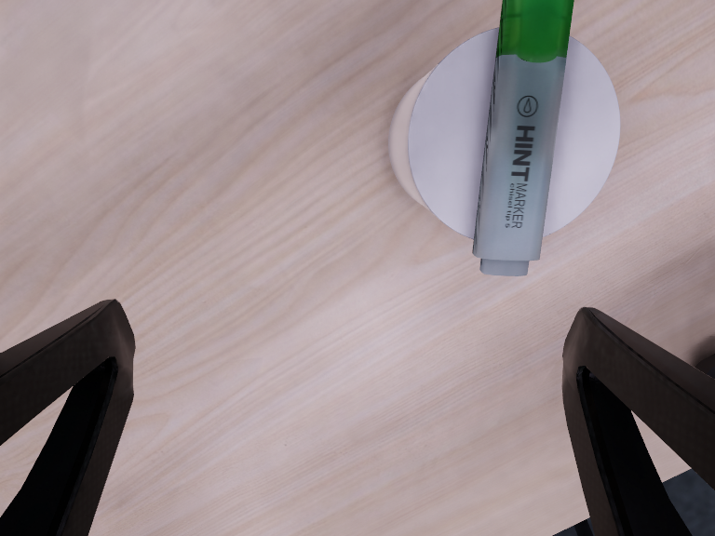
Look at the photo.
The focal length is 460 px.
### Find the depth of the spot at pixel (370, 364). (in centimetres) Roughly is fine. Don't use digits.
Thirty-one centimetres.

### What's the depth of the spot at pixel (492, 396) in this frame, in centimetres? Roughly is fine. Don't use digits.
Thirty-two centimetres.

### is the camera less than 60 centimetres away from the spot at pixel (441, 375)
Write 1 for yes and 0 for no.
1

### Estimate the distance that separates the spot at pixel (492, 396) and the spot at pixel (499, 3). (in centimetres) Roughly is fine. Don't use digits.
Twenty-four centimetres.

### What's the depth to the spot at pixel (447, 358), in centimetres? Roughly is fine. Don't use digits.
Thirty-one centimetres.

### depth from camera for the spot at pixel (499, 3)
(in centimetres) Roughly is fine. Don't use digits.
Twenty-five centimetres.

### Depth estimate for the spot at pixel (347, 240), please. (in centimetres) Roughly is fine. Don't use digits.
Twenty-nine centimetres.

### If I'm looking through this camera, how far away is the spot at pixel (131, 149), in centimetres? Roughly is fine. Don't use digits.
Twenty-seven centimetres.

